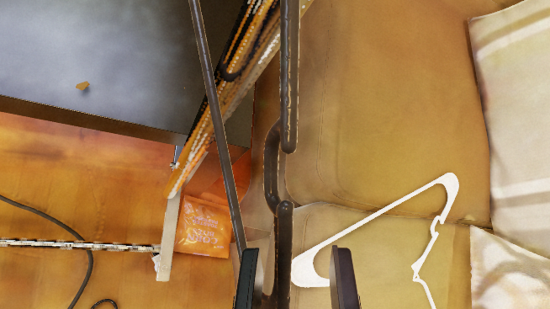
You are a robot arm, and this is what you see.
Which side of the fingers is the point at x=224, y=39 on, and how far over?
a) right 10.3 centimetres
b) left 10.3 centimetres
Answer:
b) left 10.3 centimetres
How far across, left or right, is the white hanger @ x=300, y=273 from the jaws?
Answer:
Right 0.5 centimetres.
In the left-right direction, how far is the point at x=328, y=157 from the fingers?
a) right 4.9 centimetres
b) left 4.9 centimetres
Answer:
a) right 4.9 centimetres
How far should you strafe to line up with the clothing rack @ x=197, y=142?
a) right 10.3 centimetres
b) left 10.3 centimetres
Answer:
b) left 10.3 centimetres
How far off is the point at x=125, y=115 from the hand's fingertips?
a) 18.1 centimetres
b) 54.1 centimetres
c) 31.3 centimetres
d) 93.4 centimetres
Answer:
c) 31.3 centimetres
How much more must the gripper move forward for its fingers to be level with the clothing rack @ x=197, y=142?
a) 8.5 centimetres
b) 4.0 centimetres
c) 1.9 centimetres
d) 18.2 centimetres
Answer:
d) 18.2 centimetres
